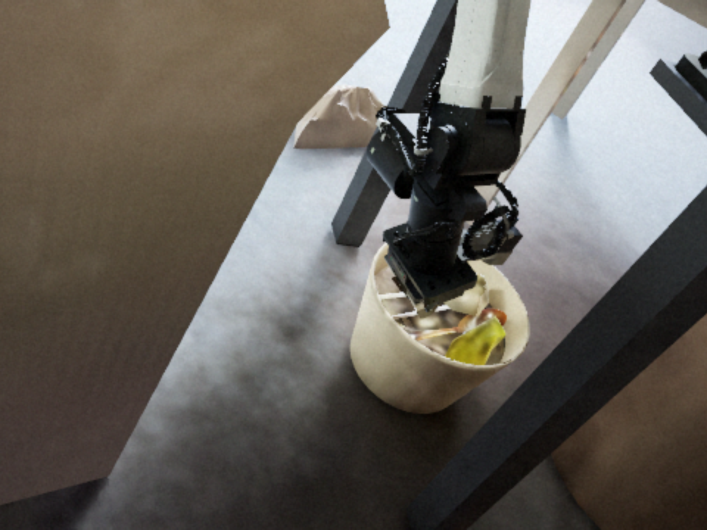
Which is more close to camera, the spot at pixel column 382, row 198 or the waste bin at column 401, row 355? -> The waste bin at column 401, row 355
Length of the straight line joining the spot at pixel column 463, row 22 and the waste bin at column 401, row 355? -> 0.368 m
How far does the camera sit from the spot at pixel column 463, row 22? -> 0.597 m
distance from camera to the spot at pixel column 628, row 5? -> 1.492 m
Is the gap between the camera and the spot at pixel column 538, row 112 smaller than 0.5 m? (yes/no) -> No
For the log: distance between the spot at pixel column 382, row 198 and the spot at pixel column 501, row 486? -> 0.464 m
